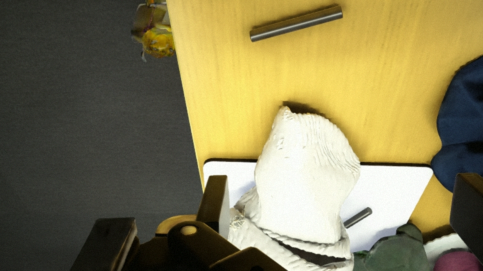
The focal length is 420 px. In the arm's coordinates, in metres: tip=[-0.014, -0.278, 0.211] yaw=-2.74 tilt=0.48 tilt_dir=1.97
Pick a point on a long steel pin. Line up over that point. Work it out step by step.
Long steel pin: at (319, 15)
Where the gripper would land: (307, 18)
Gap right in the image ≈ 0.007 m
Gap up in the image ≈ 0.001 m
Image right, in the arm's axes = (cos(yaw), sin(yaw)) = (cos(-2.74), sin(-2.74)) = (-0.920, -0.391)
Image up, in the arm's axes = (-sin(yaw), cos(yaw)) = (0.391, -0.920)
Move = gap right * image right + gap up * image up = 0.007 * (-0.920, -0.391) + 0.001 * (0.391, -0.920) = (-0.006, -0.004) m
Target = tip + move = (-0.014, -0.278) + (-0.006, -0.004) = (-0.020, -0.282) m
Distance to move = sqrt((-0.006)^2 + (-0.004)^2) = 0.007 m
Lined up before moving (within 0.02 m)? 0.007 < 0.02, so yes
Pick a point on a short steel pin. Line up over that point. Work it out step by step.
Short steel pin: at (352, 220)
Where the gripper would land: (307, 18)
Gap right in the image ≈ 0.057 m
Gap up in the image ≈ -0.221 m
Image right, in the arm's axes = (cos(yaw), sin(yaw)) = (cos(-2.74), sin(-2.74)) = (-0.920, -0.391)
Image up, in the arm's axes = (-sin(yaw), cos(yaw)) = (0.391, -0.920)
Move = gap right * image right + gap up * image up = 0.057 * (-0.920, -0.391) + (-0.221) * (0.391, -0.920) = (-0.139, 0.181) m
Target = tip + move = (-0.014, -0.278) + (-0.139, 0.181) = (-0.153, -0.097) m
Distance to move = sqrt((-0.139)^2 + 0.181^2) = 0.228 m
Lined up before moving (within 0.02 m)? 0.228 >= 0.02, so no
